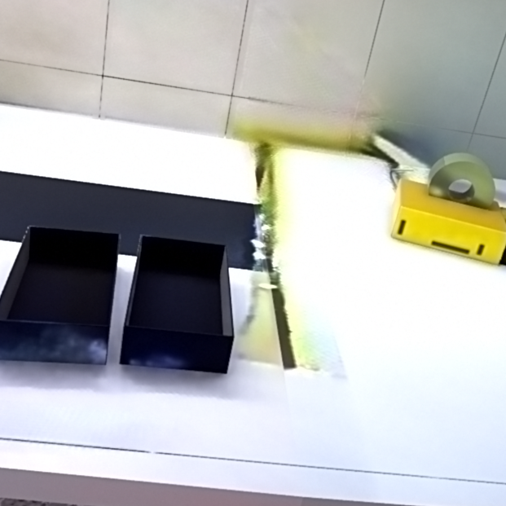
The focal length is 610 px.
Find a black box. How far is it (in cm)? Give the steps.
Pixel: (168, 295)
Endpoints: (128, 299), (232, 311)
Apparent size = sqrt((232 - 128)**2 + (311 - 299)**2) = 105 px
Physical size ~ 10.8 cm
Distance = focal length * physical size / apparent size = 610 * 10.8 / 105 = 62.7 cm
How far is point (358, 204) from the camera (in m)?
1.036
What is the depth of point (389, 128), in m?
1.241
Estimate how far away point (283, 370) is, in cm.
61.0
